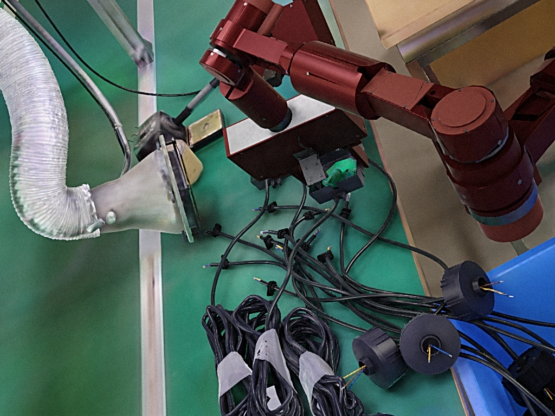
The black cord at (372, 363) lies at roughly 1.4 meters from the camera.
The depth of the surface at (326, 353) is 1.5 meters.
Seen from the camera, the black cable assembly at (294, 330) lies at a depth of 1.5 meters.
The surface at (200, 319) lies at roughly 1.7 meters from the camera.
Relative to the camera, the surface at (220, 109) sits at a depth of 2.1 meters.
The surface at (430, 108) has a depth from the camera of 1.1 meters.
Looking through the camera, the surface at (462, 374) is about 1.4 meters away.
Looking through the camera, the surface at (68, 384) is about 1.8 meters away.
